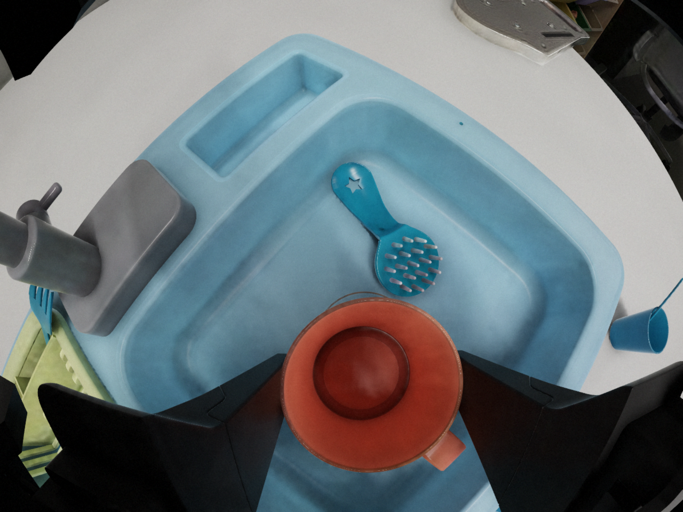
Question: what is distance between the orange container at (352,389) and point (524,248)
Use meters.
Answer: 0.130 metres.

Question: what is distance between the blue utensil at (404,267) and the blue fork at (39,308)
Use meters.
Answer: 0.196 metres.

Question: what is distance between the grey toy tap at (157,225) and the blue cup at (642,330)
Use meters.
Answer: 0.342 metres.

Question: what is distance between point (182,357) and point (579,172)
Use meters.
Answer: 0.396 metres.

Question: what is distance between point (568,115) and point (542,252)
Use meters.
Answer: 0.260 metres.

